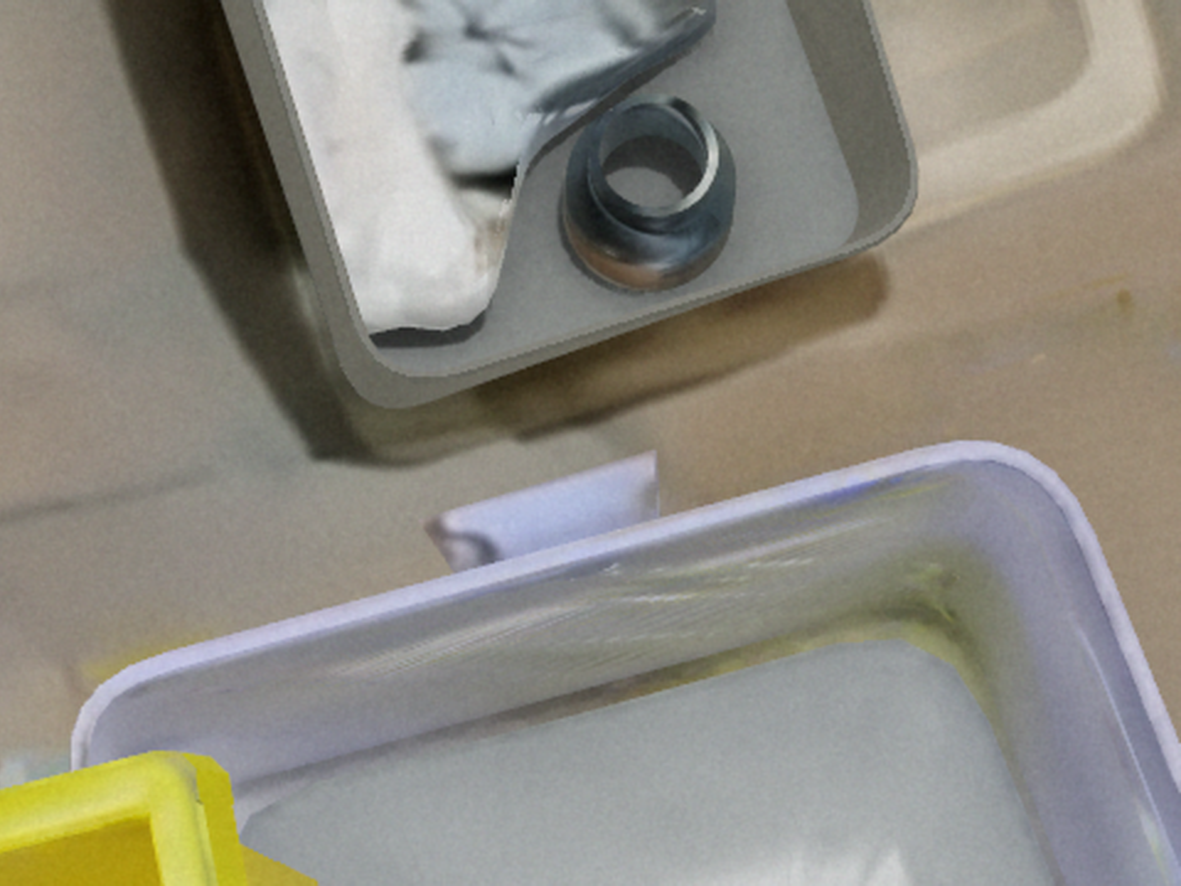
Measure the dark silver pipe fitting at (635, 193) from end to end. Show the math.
Actual size ≈ 4.6 cm
Endpoints: (564, 193), (735, 193)
Size in the image = 735 − 564 = 171 px
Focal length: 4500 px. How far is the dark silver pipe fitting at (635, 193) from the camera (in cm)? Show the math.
Depth = focal length × actual size / size in the image = 4500 × 4.6 / 171 = 121.1 cm
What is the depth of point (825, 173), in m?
1.241
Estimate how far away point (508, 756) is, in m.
1.123
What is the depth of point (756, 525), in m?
1.074
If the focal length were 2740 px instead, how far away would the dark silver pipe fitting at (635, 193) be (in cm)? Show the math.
Depth = focal length × actual size / size in the image = 2740 × 4.6 / 171 = 73.7 cm
